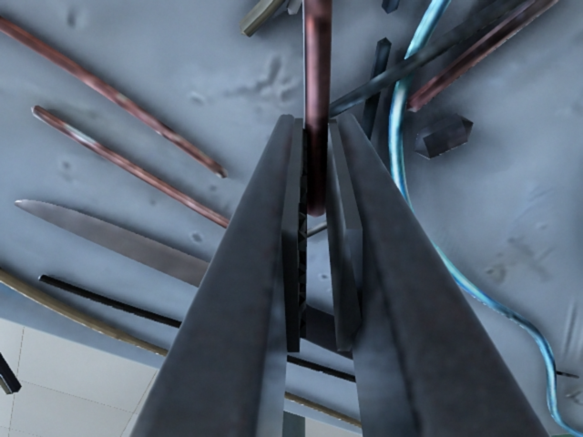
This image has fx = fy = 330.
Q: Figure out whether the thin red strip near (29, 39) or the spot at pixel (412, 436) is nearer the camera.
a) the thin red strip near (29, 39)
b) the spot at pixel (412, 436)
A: b
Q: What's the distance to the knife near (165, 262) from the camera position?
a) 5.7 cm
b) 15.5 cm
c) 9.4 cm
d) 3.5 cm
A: b
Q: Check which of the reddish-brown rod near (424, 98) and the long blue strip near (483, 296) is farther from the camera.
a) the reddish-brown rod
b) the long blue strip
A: b
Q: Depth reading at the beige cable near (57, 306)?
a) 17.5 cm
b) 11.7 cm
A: a
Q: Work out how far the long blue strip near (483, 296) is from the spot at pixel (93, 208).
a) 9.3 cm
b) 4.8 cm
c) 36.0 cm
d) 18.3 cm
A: d
